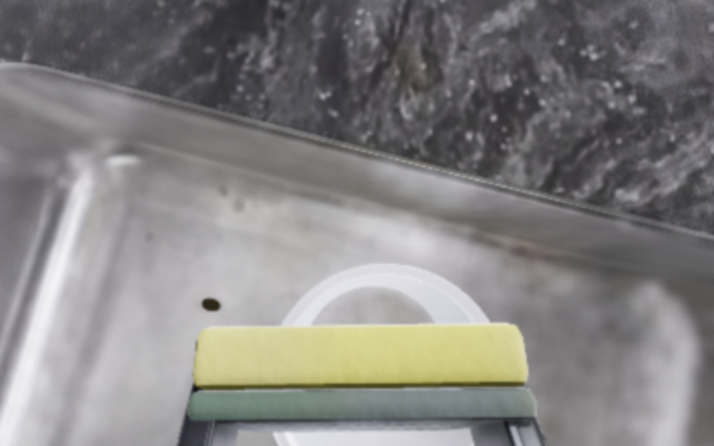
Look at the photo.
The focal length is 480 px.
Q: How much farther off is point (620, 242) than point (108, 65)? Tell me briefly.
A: Close to 49 mm.
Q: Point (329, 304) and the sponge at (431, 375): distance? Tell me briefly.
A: I get 211 mm.
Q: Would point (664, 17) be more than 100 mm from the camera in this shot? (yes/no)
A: yes
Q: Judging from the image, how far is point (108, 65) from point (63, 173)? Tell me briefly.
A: My estimate is 129 mm.
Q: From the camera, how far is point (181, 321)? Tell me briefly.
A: It's about 300 mm away.
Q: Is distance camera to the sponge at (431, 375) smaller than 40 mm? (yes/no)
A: no
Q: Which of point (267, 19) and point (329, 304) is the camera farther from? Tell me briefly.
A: Point (329, 304) is deeper.
